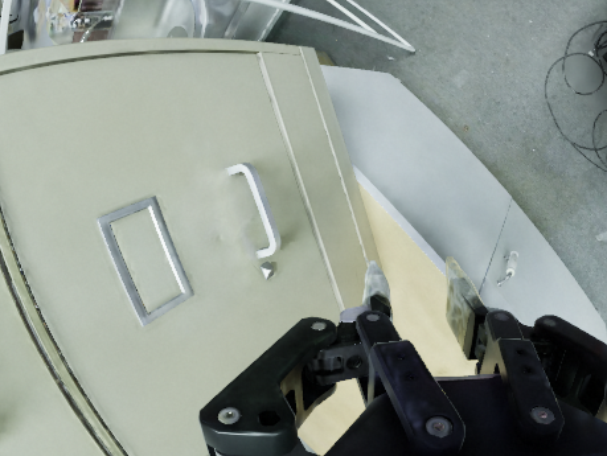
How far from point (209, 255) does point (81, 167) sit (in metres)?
0.136

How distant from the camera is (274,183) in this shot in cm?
39.5

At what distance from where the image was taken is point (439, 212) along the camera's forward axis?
66.5 cm

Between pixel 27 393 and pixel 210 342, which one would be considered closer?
pixel 27 393

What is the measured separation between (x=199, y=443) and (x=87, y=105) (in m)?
0.291

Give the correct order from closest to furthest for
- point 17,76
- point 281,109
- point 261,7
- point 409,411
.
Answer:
1. point 409,411
2. point 17,76
3. point 281,109
4. point 261,7

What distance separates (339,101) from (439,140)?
0.384 metres

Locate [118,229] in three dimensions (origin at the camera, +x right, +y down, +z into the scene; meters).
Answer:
(-0.141, -0.002, 0.254)

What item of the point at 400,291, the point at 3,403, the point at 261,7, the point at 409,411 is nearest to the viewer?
the point at 409,411

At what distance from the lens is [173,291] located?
283 millimetres

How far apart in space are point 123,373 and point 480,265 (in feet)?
2.007

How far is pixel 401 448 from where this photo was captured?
6.5cm

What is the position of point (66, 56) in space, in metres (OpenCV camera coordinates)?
(-0.189, -0.139, 0.226)

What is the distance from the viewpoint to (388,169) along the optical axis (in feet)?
2.156

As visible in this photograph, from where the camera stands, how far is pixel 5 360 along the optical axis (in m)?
0.168

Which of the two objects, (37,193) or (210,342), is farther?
(210,342)

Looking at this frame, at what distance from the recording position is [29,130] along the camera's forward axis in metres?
0.205

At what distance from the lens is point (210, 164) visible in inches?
13.08

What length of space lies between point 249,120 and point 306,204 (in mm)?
120

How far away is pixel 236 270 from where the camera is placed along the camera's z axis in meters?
0.337

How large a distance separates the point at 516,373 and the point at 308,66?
0.474 metres

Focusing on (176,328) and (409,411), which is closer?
(409,411)

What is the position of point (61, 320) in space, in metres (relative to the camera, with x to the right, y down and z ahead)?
(-0.169, 0.058, 0.208)
